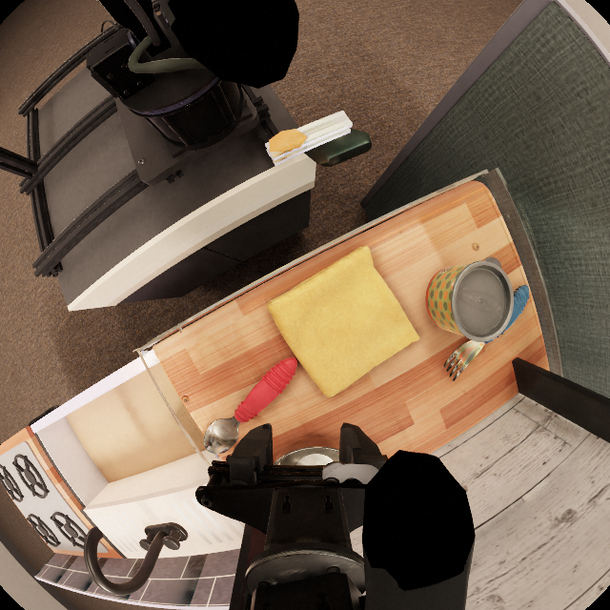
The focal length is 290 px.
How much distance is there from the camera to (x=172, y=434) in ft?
1.21

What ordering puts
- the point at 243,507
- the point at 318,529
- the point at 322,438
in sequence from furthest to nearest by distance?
1. the point at 322,438
2. the point at 243,507
3. the point at 318,529

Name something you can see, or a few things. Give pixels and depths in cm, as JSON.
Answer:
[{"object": "fork", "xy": [461, 355], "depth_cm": 25.6}, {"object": "yellow napkin", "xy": [350, 315], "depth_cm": 24.5}, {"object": "spoon", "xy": [254, 402], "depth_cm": 24.5}]

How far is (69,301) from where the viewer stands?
0.30 metres

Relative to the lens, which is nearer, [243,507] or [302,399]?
[243,507]

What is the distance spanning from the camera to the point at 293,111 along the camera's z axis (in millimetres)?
746

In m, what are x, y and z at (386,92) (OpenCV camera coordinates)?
(0.270, -0.703, 0.738)

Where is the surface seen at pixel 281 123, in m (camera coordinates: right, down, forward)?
(-0.027, -0.211, 0.285)

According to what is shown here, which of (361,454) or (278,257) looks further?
(278,257)

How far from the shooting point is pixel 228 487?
0.10 m

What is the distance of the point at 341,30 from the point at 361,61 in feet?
0.65

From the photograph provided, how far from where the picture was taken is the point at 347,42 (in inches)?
28.41

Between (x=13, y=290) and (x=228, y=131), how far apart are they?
4.375 feet

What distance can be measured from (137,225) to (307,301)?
0.23 meters

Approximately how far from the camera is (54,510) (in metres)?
0.28

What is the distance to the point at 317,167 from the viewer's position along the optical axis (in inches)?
29.86

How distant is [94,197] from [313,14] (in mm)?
1132

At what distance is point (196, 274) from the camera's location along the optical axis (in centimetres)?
55.8
